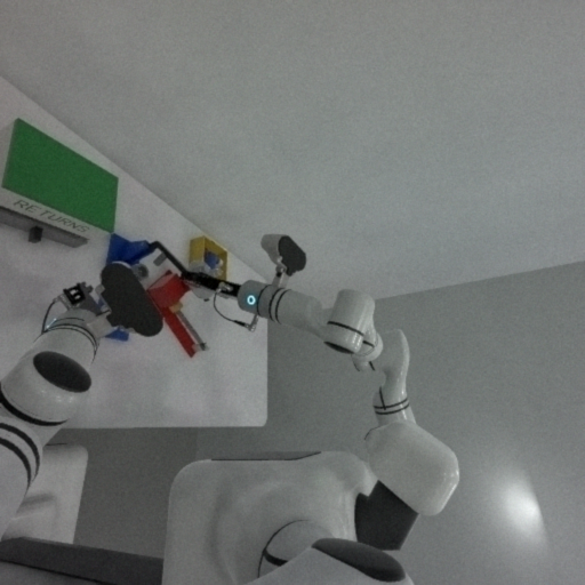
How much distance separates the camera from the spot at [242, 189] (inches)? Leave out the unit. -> 34.9
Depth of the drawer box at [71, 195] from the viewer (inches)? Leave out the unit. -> 21.4
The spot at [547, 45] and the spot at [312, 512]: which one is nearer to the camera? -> spot at [312, 512]
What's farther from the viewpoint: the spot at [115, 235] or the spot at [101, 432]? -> spot at [101, 432]
